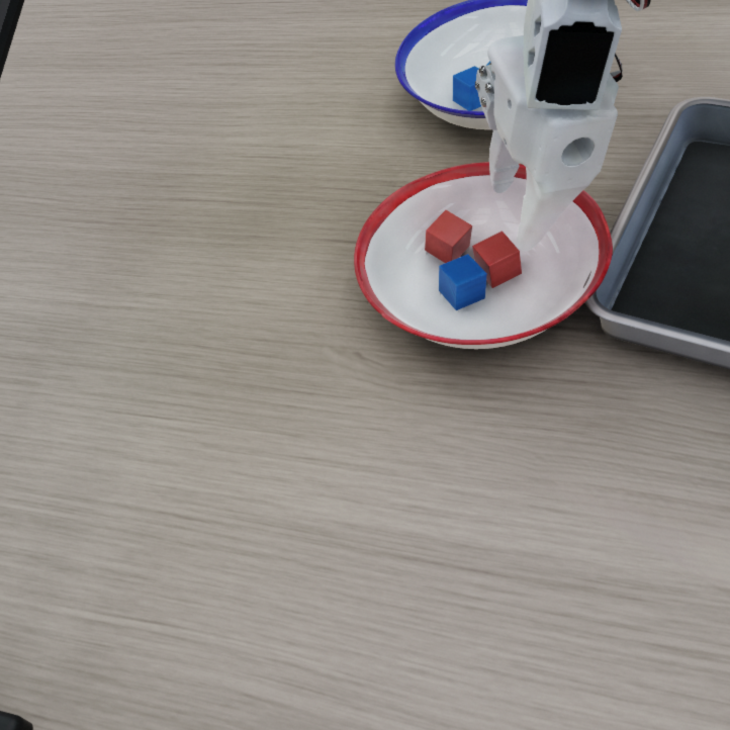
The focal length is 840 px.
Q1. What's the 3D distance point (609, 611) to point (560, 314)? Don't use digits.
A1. One hundred forty-seven millimetres

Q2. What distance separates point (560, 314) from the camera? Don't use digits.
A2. Four hundred thirty-one millimetres

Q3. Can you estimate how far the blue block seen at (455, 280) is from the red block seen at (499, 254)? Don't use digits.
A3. Thirty-one millimetres

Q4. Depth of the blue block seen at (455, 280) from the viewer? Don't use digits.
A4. Four hundred sixty-five millimetres

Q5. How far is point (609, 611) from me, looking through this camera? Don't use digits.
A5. Three hundred sixty-nine millimetres

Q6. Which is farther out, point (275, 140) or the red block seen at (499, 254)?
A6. Point (275, 140)

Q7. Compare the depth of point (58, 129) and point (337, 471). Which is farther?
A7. Point (58, 129)

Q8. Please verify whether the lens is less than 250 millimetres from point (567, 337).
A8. No

